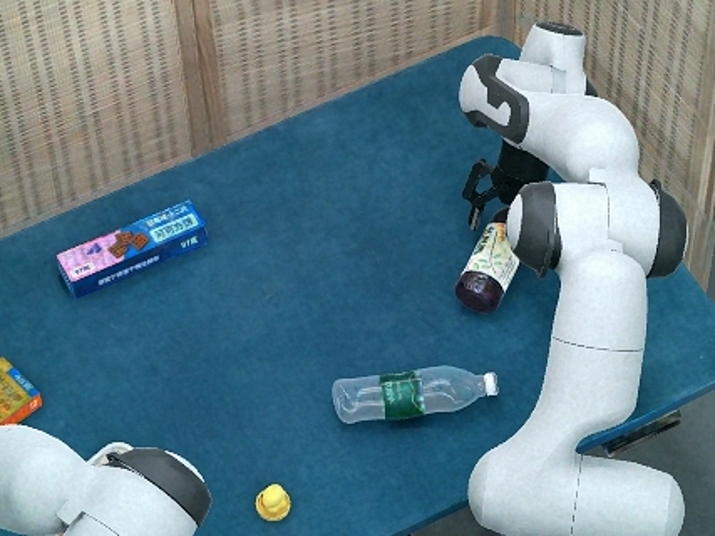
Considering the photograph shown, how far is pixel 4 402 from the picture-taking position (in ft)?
10.66

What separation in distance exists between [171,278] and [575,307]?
85.3 centimetres

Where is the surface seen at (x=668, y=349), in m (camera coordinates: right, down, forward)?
(0.443, 0.115, 3.321)

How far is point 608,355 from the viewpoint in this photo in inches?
106.84

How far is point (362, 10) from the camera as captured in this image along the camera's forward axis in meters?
3.89

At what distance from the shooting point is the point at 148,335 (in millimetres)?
3340

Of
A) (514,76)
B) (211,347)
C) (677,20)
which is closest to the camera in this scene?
(514,76)

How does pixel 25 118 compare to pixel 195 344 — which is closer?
pixel 195 344

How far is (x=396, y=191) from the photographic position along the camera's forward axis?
137.06 inches

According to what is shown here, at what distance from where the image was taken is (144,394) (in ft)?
10.78

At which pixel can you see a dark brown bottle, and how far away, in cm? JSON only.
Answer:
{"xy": [491, 283], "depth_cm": 331.2}

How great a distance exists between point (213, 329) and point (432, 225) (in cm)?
36.5

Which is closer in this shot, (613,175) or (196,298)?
(613,175)

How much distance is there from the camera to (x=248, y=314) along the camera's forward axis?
3.36 metres

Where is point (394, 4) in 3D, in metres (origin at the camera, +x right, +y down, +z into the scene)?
(0.062, -0.441, 3.906)

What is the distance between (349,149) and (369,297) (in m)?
0.27

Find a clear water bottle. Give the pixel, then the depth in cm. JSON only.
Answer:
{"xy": [422, 389], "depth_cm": 321.6}

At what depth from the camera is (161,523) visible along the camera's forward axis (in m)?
2.37

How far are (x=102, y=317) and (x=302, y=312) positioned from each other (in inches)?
11.28
